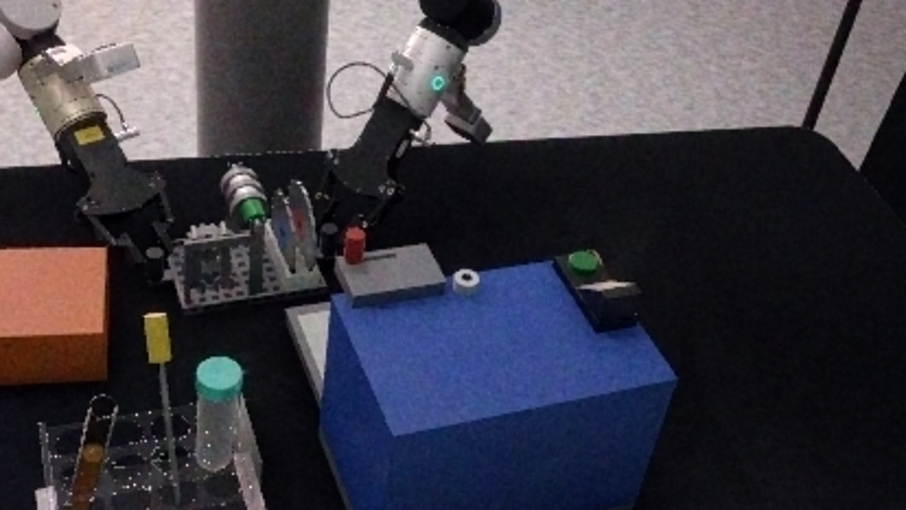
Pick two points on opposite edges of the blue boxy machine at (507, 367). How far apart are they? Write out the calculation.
Actual span ≈ 27.6 cm
Edge pixels: (319, 413), (647, 333)
Span in the image = √((647 - 319)² + (413 - 333)²) = 338 px
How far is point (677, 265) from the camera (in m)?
1.305
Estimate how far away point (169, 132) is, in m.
2.632
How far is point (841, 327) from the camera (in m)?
1.262
